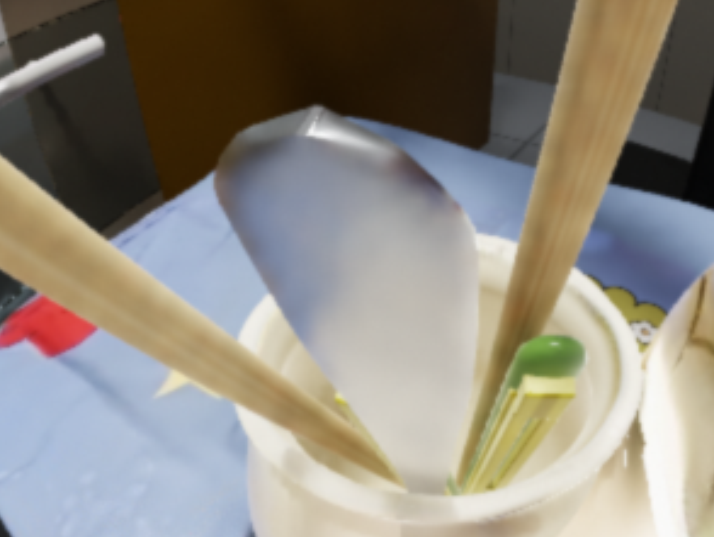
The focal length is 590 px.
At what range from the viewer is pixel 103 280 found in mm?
45

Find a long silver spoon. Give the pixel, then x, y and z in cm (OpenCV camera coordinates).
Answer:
[392, 341], at (0.2, 0.5, 3.9)

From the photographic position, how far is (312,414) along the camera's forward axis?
8.3 centimetres

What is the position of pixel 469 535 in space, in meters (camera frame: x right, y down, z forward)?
(0.018, 0.044, 0.089)

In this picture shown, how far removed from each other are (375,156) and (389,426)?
0.141ft

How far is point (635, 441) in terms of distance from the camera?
103mm

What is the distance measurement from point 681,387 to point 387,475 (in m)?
0.065

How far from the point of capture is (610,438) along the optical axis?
8.8 centimetres

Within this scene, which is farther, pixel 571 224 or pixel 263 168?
pixel 571 224

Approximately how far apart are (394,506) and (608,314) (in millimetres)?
63

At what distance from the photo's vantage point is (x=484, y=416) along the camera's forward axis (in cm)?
10.8

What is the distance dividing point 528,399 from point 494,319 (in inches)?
3.15

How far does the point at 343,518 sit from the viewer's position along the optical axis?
9.3 centimetres

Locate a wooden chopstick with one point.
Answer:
[86, 280]

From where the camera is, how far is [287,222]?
2.9 centimetres

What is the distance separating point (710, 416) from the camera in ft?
0.272

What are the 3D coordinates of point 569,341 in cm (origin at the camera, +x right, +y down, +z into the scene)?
(2.6, 0.8, 6.8)
